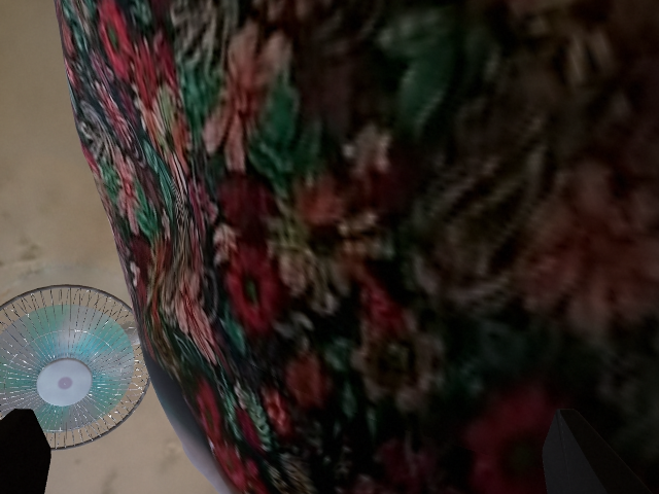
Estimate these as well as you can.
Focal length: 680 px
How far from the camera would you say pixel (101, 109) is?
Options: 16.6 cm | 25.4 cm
25.4 cm
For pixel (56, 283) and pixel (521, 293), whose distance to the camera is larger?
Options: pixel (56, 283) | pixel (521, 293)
pixel (56, 283)
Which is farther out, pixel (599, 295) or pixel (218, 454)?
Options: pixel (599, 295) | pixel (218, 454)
pixel (218, 454)
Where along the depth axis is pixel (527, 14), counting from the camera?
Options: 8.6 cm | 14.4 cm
14.4 cm
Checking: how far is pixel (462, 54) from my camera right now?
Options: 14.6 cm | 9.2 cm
14.6 cm
